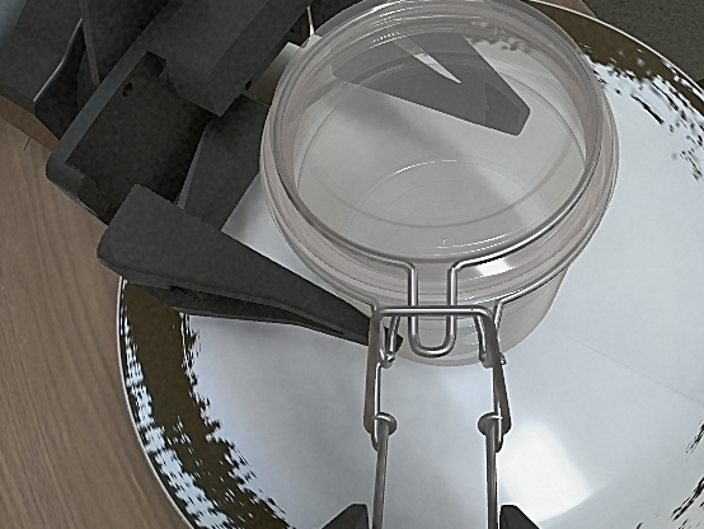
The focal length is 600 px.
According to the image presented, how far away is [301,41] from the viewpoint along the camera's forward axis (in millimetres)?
218

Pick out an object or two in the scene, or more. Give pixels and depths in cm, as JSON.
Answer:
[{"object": "clear container", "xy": [468, 163], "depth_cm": 11.2}]

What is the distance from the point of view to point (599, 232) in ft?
0.710

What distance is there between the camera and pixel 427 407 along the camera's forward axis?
0.678ft

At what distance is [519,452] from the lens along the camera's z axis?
0.195 m

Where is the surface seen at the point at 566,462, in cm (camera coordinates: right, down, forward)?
(7.3, 6.9, 19.1)

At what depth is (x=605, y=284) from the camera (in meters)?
0.209

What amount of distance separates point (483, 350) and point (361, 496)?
10.6cm

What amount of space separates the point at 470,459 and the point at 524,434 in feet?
0.068

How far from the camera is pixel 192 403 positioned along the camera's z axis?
0.218m

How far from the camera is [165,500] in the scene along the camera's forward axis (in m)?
0.216

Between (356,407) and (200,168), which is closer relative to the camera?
(200,168)

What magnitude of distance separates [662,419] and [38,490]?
25.6 cm

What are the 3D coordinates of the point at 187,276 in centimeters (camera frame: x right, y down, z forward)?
(-3.9, 0.2, 13.9)

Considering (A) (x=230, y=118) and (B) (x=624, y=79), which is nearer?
(A) (x=230, y=118)

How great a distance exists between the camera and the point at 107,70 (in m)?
0.148

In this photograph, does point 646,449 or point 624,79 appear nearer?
point 646,449
